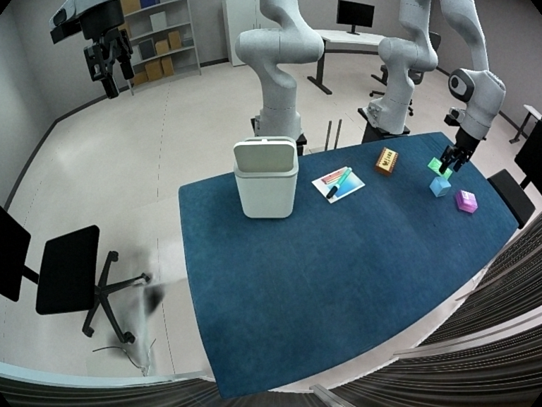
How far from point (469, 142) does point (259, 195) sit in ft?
1.942

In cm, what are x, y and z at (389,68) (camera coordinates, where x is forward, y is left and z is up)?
(65.3, -43.3, 49.3)

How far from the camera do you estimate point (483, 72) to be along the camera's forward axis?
12.48 inches

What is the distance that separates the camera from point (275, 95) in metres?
0.629

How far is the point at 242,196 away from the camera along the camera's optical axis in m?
0.526

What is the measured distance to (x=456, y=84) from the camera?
404mm

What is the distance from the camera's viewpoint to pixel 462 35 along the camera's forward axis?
0.358 metres

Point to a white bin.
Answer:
(267, 181)

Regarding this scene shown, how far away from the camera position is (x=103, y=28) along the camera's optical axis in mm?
201

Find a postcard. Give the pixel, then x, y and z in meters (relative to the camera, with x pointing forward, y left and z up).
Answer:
(349,182), at (0.669, -0.242, 0.064)

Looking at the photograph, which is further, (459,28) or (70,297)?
(70,297)

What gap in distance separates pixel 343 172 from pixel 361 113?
1.388 ft

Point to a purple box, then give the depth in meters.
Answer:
(471, 203), 0.560 meters

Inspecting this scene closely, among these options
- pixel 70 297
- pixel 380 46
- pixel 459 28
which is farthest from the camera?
pixel 70 297

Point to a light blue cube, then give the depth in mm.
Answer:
[437, 184], 615 mm

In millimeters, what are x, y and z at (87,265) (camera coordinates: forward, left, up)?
(761, 822, -277)

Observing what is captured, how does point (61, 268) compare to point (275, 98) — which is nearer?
point (275, 98)

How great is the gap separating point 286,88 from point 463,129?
52.8 cm

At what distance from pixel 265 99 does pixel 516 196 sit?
5.909 ft

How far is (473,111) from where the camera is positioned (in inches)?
15.21
